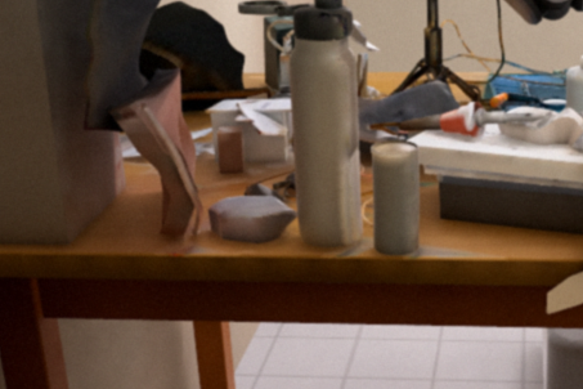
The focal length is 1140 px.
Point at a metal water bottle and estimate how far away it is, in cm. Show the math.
Location: (332, 81)
Edge pixels: (322, 40), (329, 247)
Apparent size = √((329 - 322)² + (247 - 40)²) = 207 px
Real size ≈ 22.6 cm
Distance from the camera = focal length · real size / apparent size = 1140 · 22.6 / 207 = 124.5 cm
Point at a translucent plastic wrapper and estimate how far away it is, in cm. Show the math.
Location: (258, 223)
Edge pixels: (209, 219), (294, 219)
Apparent size = 294 - 209 = 85 px
Real size ≈ 10.1 cm
Distance from the camera = focal length · real size / apparent size = 1140 · 10.1 / 85 = 135.5 cm
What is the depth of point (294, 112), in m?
1.231
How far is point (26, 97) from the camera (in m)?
1.235
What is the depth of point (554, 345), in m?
2.252
